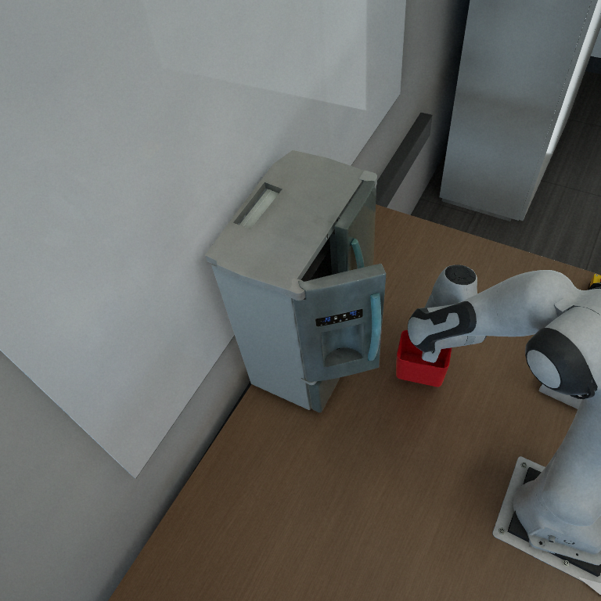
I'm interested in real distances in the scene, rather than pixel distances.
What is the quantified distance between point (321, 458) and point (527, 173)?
1.829m

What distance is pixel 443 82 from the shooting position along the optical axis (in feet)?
8.560

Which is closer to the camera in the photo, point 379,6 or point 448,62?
point 379,6

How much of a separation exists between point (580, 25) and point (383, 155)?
837 millimetres

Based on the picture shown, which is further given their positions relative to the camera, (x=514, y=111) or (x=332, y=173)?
(x=514, y=111)

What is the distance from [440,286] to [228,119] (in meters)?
0.592

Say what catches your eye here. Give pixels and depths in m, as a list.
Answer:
- grey toy fridge (278, 275): 1.085 m

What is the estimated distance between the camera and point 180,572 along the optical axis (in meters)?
1.307

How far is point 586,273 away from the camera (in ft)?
5.625

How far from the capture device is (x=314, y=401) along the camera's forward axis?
4.741 feet

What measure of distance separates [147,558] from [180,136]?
3.314 ft

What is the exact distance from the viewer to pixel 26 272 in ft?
2.572

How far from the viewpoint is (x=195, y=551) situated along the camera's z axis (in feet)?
4.371

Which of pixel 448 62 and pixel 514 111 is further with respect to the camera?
pixel 448 62

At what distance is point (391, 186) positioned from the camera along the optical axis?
2.200 metres

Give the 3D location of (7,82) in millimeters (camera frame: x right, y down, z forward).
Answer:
(-360, -267, 663)

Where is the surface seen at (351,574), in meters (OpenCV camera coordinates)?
(0.121, 0.644, 1.271)

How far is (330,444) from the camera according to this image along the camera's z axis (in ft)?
4.791
